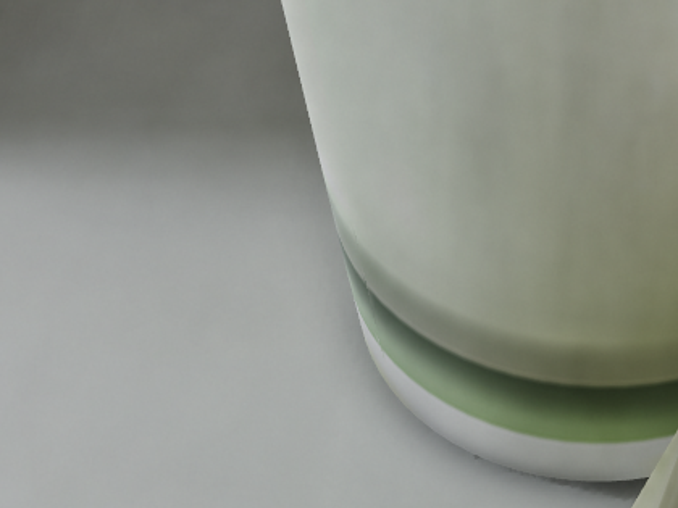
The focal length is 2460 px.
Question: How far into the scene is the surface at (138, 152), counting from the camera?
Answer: 0.296 m.

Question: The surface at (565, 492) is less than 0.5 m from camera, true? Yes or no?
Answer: Yes.

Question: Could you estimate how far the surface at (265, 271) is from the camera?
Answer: 0.283 m.

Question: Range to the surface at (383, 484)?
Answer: 0.264 m.

